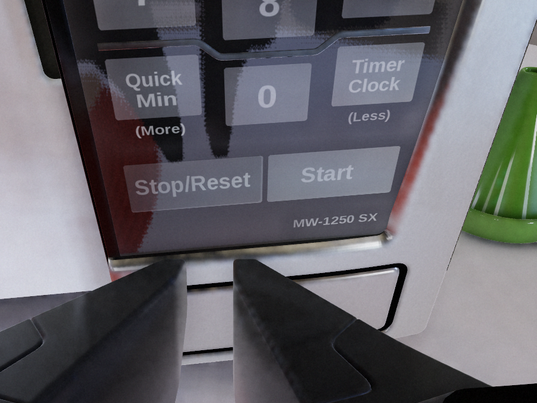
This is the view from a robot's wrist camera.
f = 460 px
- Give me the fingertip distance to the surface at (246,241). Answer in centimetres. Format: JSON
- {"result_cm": 2.7}
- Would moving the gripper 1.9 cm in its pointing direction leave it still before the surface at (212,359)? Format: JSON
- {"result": true}
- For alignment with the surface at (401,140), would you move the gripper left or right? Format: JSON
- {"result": "right"}
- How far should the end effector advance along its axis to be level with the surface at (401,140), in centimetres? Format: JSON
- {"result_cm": 1.9}
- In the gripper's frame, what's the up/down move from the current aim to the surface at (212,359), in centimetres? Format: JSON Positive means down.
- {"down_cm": 4.0}
